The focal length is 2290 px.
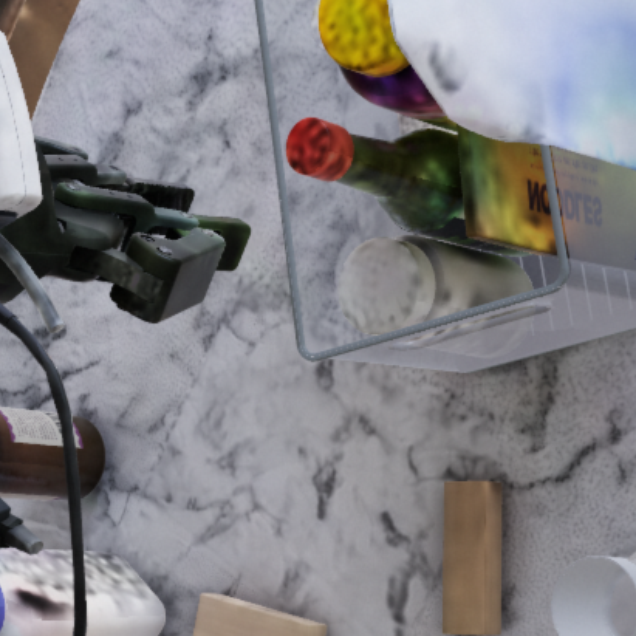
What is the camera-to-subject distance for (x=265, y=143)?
1.239 metres

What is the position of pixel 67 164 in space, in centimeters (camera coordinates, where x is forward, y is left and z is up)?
(89.0, 9.7, 6.0)

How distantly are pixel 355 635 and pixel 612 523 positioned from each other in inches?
6.29

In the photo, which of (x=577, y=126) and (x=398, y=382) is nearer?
(x=577, y=126)

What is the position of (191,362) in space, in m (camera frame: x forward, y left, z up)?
(1.254, 0.070, -0.025)

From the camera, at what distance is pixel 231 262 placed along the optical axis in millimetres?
939

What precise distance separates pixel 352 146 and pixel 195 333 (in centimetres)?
28.7

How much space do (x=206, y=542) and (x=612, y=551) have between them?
0.818 ft

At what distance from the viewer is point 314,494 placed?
3.916 ft

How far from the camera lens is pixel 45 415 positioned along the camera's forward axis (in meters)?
1.259

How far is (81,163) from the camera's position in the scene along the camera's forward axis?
90.0 centimetres

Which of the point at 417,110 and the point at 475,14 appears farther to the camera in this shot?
the point at 417,110

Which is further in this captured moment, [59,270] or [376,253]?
[376,253]

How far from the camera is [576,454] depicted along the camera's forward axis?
3.617 ft

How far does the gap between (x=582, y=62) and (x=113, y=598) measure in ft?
1.321

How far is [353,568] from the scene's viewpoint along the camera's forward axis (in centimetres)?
117.4

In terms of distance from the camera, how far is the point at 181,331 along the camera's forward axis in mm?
1260
